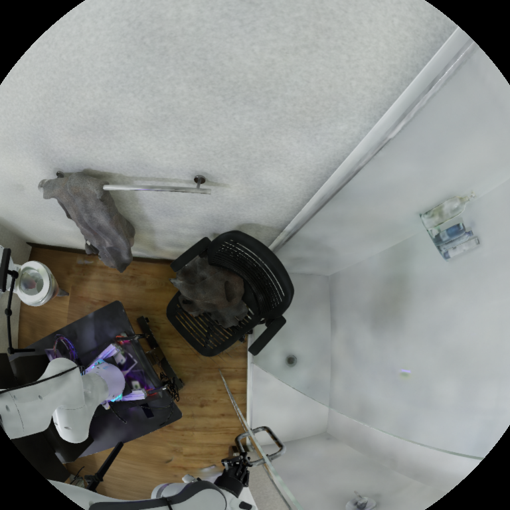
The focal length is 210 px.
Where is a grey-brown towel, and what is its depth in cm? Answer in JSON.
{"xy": [209, 289], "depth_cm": 107.4}
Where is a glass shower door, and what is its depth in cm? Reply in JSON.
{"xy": [250, 432], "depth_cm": 47.7}
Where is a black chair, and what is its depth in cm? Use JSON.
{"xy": [259, 290], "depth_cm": 102.6}
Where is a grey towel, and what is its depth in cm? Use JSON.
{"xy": [105, 240], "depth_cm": 82.6}
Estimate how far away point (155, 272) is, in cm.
155.7
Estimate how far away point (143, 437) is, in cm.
107.3
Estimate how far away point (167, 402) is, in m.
0.705
